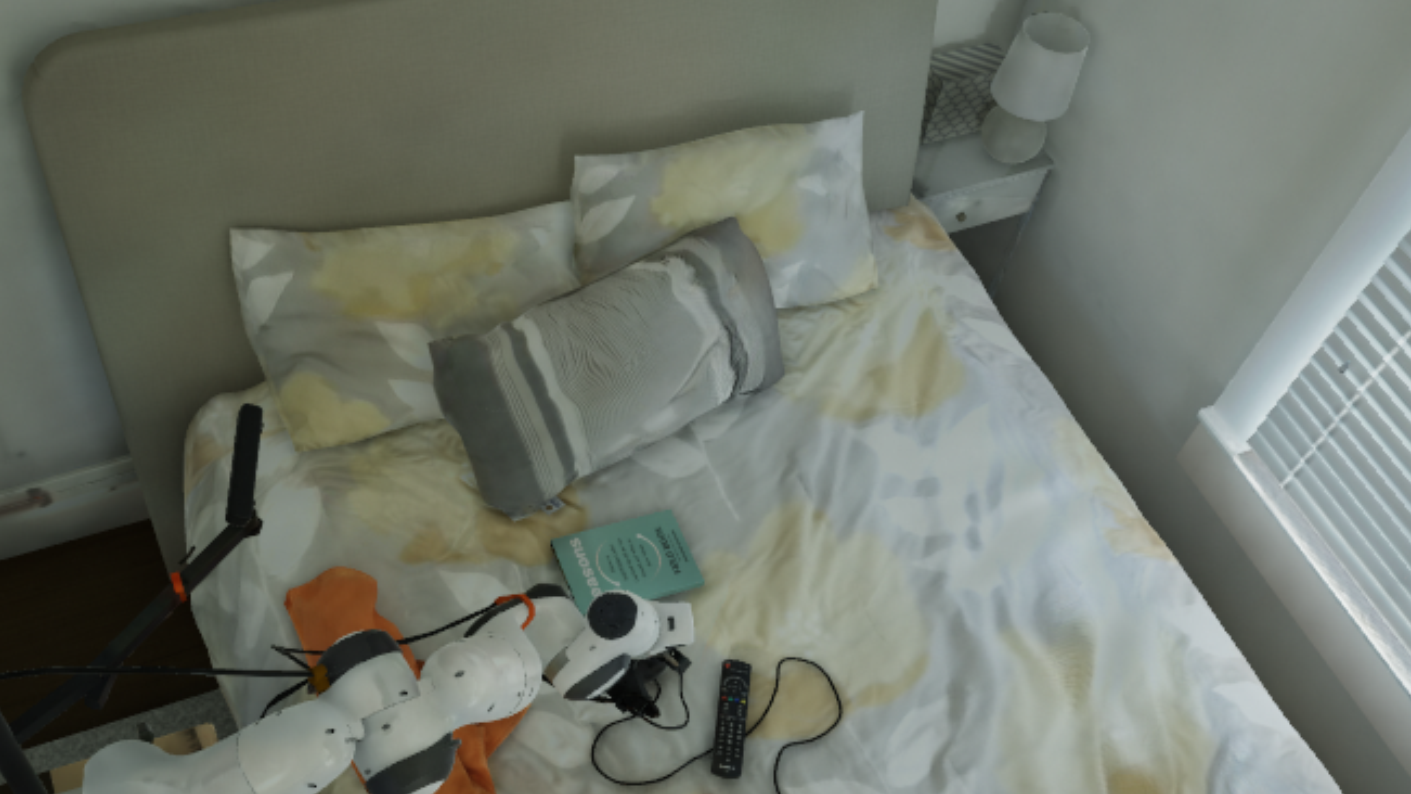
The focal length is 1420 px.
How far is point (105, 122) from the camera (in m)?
2.242
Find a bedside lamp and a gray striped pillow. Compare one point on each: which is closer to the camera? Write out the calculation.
Bedside lamp: pixel (1045, 55), depth ≈ 292.0 cm
Gray striped pillow: pixel (668, 302), depth ≈ 253.2 cm
Compare the depths: 253.2 < 292.0
Closer to the camera: gray striped pillow
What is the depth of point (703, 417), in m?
2.699
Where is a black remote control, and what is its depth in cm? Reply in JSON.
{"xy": [727, 760], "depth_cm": 231.2}
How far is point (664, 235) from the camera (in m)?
2.641
